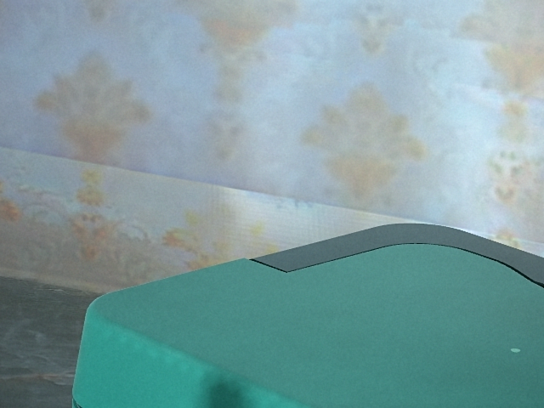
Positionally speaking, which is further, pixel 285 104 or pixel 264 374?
pixel 285 104

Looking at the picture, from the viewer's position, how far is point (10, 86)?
104.6cm

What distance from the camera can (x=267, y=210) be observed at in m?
1.012

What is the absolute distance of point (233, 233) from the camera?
102.2 cm

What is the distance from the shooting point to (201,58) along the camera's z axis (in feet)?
3.297

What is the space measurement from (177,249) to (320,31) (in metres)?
0.137

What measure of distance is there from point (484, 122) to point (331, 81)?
7.7 centimetres

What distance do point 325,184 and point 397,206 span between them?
0.037 meters

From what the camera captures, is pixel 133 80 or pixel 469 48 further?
pixel 133 80

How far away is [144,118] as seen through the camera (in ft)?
3.358

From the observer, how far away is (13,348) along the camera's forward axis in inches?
38.20

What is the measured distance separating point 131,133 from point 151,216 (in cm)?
4.3

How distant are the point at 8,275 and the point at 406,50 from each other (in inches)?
9.88

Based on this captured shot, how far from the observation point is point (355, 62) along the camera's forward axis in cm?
97.7

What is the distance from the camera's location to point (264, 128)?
3.288 feet

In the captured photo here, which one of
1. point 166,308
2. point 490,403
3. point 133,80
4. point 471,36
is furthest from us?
point 133,80

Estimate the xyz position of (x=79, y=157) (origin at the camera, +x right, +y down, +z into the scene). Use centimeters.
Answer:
(-9.7, -2.3, 104.3)

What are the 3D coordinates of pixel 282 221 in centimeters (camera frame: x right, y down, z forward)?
(0.5, 0.8, 101.1)

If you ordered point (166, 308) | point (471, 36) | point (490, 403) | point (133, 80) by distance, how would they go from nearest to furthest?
point (490, 403)
point (166, 308)
point (471, 36)
point (133, 80)

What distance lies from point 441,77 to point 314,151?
7.5 centimetres

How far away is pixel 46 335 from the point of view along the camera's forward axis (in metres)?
0.990

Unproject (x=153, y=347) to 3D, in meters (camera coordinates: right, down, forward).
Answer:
(-0.032, 0.038, 0.555)

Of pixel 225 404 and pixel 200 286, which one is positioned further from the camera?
pixel 200 286
